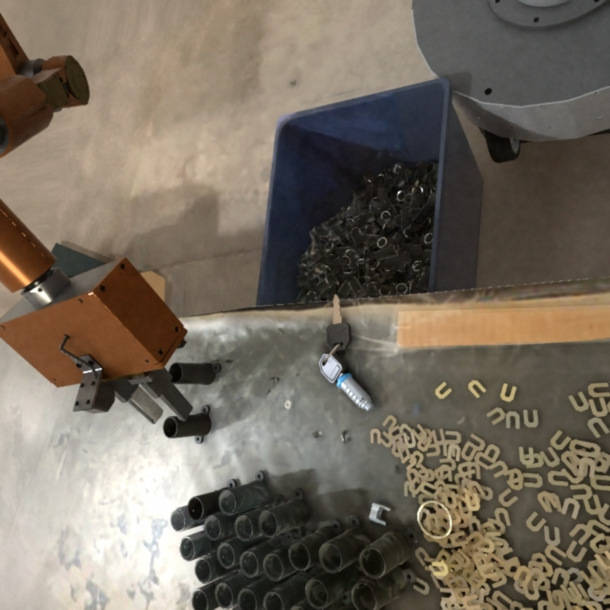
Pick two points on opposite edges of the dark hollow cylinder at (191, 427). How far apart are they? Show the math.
Real size ≈ 4.8 cm
Opposite edges: (166, 436), (211, 421)
Size in pixels = √((211 − 166)² + (436 − 421)²) = 47 px
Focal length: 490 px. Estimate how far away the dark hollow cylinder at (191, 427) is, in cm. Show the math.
Distance = focal length × real size / size in pixels = 490 × 4.8 / 47 = 50.0 cm
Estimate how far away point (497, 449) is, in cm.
34.8
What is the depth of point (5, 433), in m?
0.747
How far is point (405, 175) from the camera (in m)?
1.145
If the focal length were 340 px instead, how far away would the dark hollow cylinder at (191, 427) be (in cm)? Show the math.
Distance = focal length × real size / size in pixels = 340 × 4.8 / 47 = 34.7 cm
